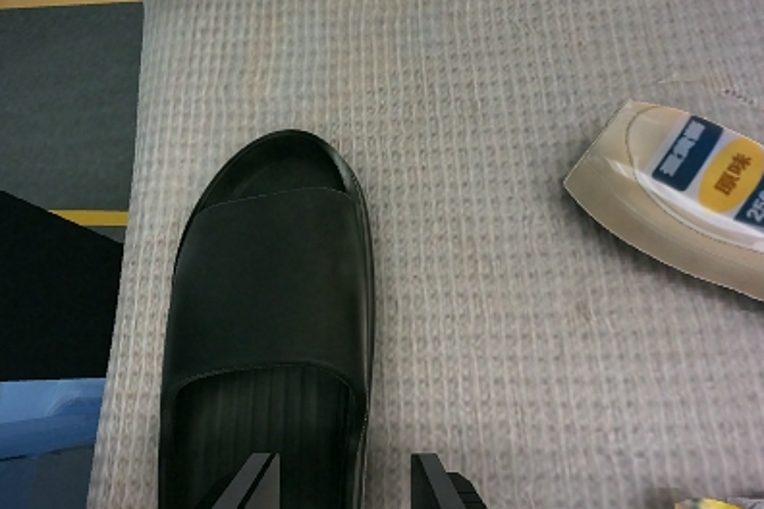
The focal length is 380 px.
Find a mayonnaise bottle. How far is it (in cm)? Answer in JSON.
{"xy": [714, 222], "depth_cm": 16.9}
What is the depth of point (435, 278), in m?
0.217
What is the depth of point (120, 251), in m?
0.404
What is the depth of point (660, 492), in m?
0.182
